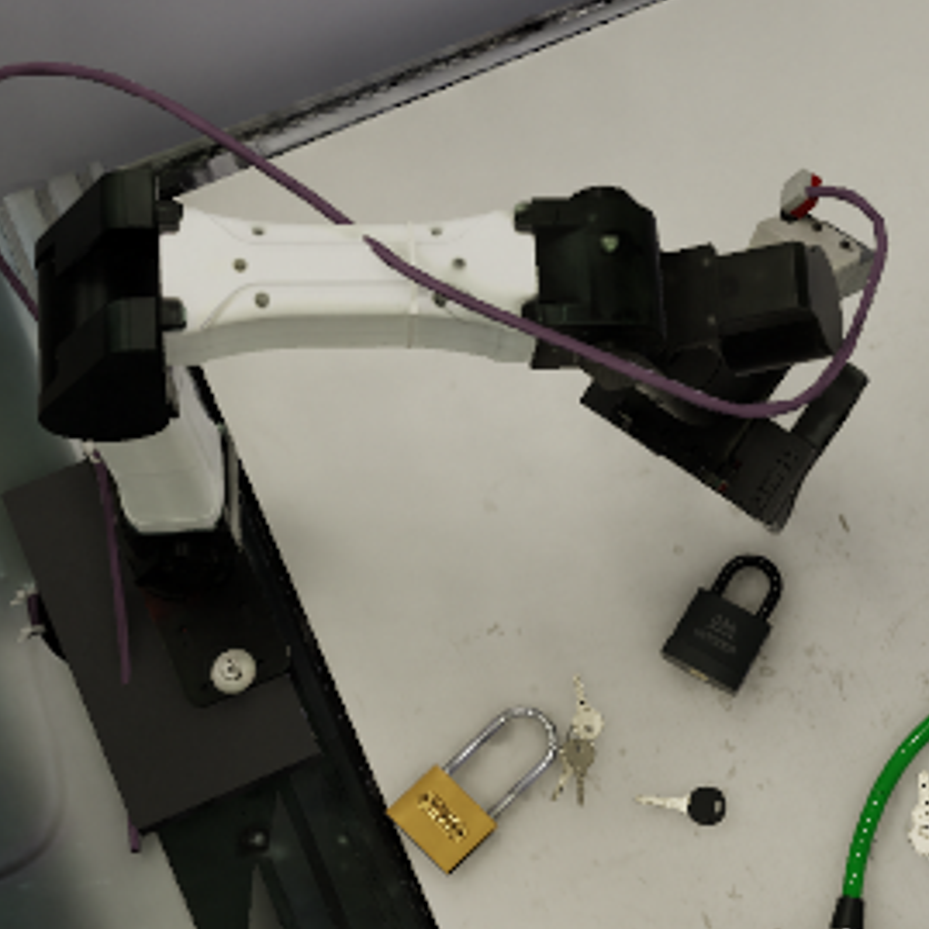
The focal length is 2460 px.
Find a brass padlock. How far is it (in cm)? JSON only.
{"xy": [436, 806], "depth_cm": 156.2}
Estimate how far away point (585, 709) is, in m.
1.593
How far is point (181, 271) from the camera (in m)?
1.155
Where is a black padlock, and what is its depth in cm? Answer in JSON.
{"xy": [726, 654], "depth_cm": 158.1}
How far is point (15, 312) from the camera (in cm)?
165.6
